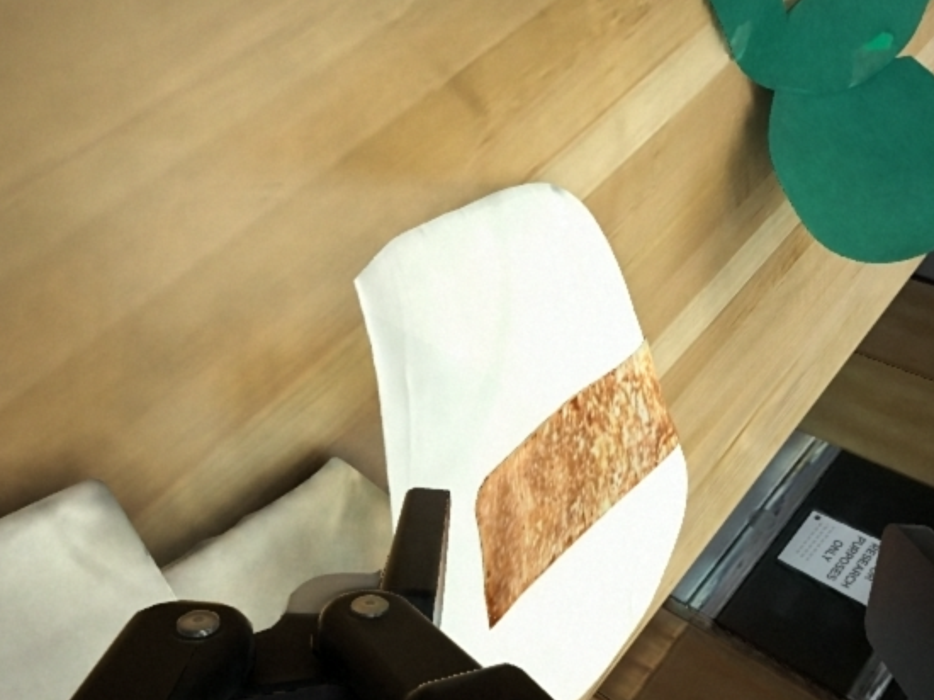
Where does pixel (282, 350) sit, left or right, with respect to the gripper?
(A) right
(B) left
(B) left
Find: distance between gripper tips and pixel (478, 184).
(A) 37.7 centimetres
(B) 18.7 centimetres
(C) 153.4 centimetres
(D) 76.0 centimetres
(B) 18.7 centimetres
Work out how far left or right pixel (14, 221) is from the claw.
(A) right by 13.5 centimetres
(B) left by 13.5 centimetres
(B) left by 13.5 centimetres
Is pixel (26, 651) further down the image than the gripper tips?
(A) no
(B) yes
(B) yes
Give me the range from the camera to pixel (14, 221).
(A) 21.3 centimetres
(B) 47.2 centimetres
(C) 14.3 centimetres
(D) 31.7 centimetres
(A) 21.3 centimetres
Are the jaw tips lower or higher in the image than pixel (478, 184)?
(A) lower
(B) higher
(A) lower
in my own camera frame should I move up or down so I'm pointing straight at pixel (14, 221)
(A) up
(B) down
(A) up
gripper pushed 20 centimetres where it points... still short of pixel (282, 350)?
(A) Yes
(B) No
(B) No
